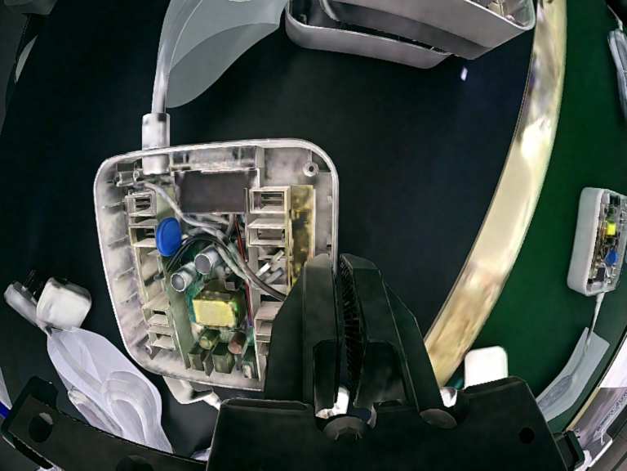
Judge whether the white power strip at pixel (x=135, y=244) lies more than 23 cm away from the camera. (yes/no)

No

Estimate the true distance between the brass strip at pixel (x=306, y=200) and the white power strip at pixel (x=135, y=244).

Roughly 7.1 cm

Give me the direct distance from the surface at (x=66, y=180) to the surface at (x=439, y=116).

Roughly 25.2 cm

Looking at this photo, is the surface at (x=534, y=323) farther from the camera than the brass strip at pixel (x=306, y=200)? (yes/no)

Yes

